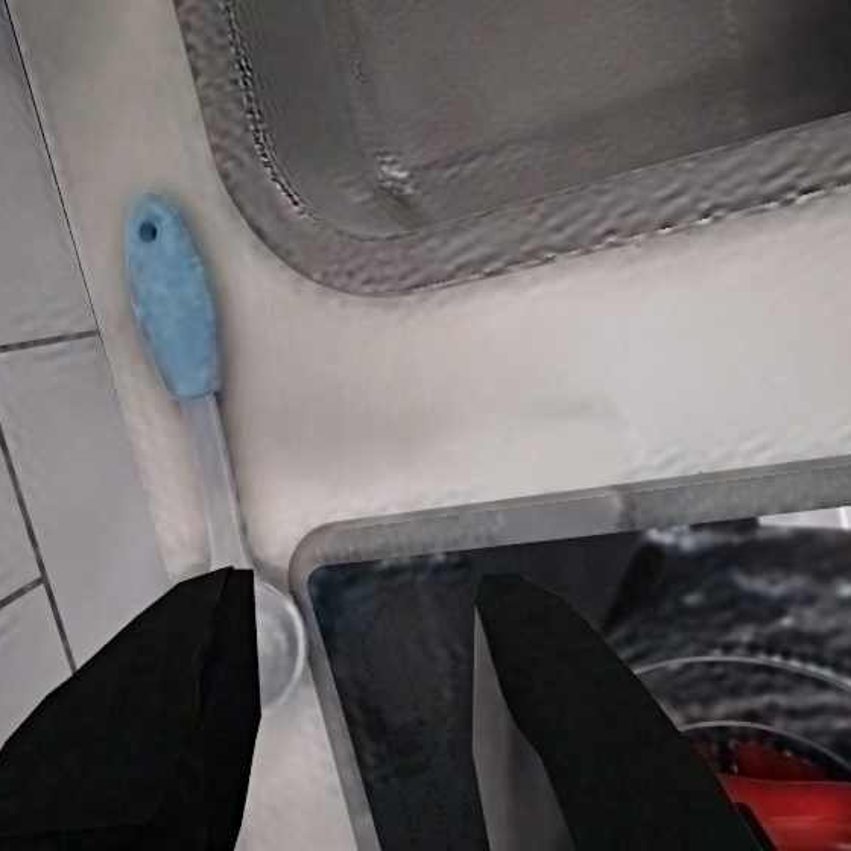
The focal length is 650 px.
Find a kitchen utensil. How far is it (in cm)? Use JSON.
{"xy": [175, 306], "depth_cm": 15.1}
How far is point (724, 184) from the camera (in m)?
0.119
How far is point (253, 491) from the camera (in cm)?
16.3
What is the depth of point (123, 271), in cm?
16.3
